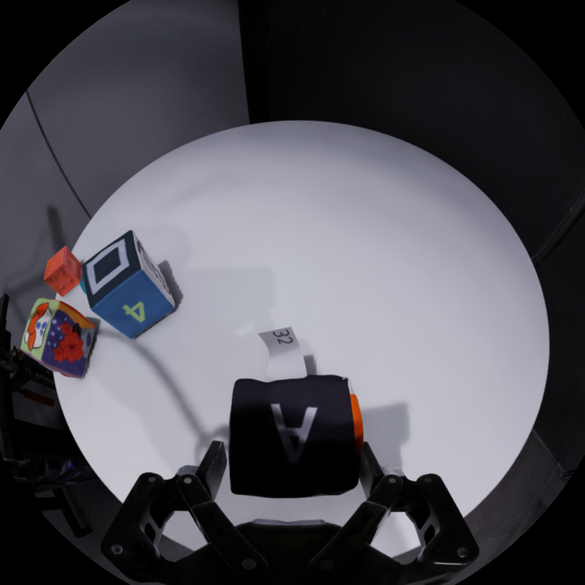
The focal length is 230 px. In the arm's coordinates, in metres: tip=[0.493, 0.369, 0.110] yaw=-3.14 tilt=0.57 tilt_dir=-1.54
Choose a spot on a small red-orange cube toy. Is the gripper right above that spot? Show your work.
Small red-orange cube toy: at (61, 280)
Where the gripper would land: (291, 438)
Offset right in the image ≈ -0.387 m
Offset up in the image ≈ 0.164 m
Image right, in the arm's axes = (cos(yaw), sin(yaw)) = (cos(-3.14), sin(-3.14)) = (-1.000, -0.002)
Image up, in the arm's axes = (-sin(yaw), cos(yaw)) = (0.002, -1.000)
Move = offset right * image right + offset up * image up = -0.387 * (-1.000, -0.002) + 0.164 * (0.002, -1.000) = (0.387, -0.163) m
Goal = tip + move = (0.493, 0.369) + (0.387, -0.163) = (0.880, 0.206) m
Distance to move = sqrt(0.387^2 + (-0.163)^2) = 0.420 m
Lined up (within 0.02 m)? 0.420 >= 0.02, so no
